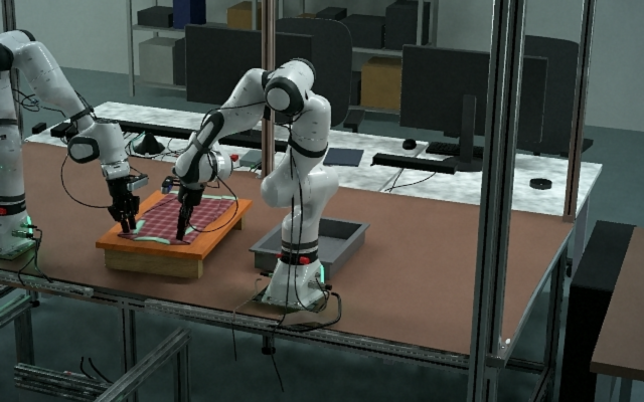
The spot at pixel (337, 358) vs the spot at pixel (85, 377): how much deeper into the scene is the first? A rough figure will do. -> 5 feet
The spot at pixel (614, 243) vs the spot at pixel (444, 349): how much deeper into the scene is the first? A rough figure will do. -> 3 feet
Please estimate how far the spot at pixel (337, 358) lies from the spot at pixel (186, 201). A rough figure will do. -> 5 feet
Does the gap between the lens and the wooden platform at (148, 252) exceed 7 feet? (Y/N) -> Y
Depth to the spot at pixel (453, 275), please. A rough figure will do. -> 12 feet
How far from the camera would you say the spot at pixel (186, 201) is? A rough figure will do. -> 12 feet
I'd like to know the distance between the spot at pixel (453, 275) and the wooden platform at (148, 252). A rough figure will do. -> 3 feet
